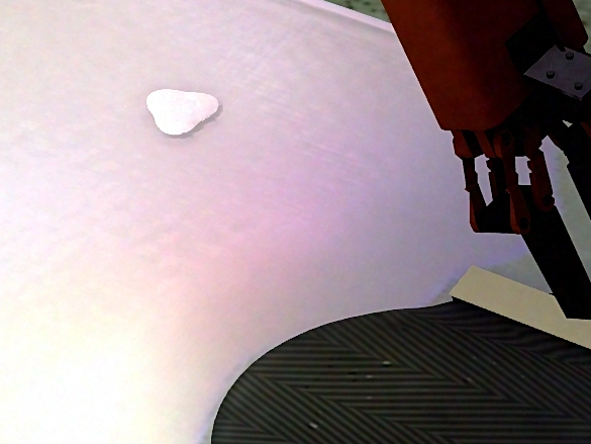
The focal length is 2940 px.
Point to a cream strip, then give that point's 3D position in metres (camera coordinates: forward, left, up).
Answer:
(492, 298), at (1.491, -0.100, -0.039)

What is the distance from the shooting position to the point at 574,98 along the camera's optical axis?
1.370 meters

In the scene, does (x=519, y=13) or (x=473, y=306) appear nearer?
(x=519, y=13)

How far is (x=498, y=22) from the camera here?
4.505 ft

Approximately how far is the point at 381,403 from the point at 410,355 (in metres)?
0.038

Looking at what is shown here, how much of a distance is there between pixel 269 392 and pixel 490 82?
0.637 ft

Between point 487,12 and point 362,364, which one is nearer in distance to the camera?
point 487,12

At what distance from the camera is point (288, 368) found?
145.5 centimetres

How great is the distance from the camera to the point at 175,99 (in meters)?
1.612

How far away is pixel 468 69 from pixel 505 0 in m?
0.040

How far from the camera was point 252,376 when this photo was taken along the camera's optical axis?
145.0cm

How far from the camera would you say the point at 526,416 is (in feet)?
4.691

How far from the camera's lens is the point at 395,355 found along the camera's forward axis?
146.3cm

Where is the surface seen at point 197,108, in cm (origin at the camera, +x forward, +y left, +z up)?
(160.6, 5.3, 6.2)

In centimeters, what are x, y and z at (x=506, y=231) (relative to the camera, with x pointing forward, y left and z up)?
(139.9, -10.0, -0.4)

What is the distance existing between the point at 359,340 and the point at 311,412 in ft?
0.189

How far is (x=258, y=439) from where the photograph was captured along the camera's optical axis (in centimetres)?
141.2
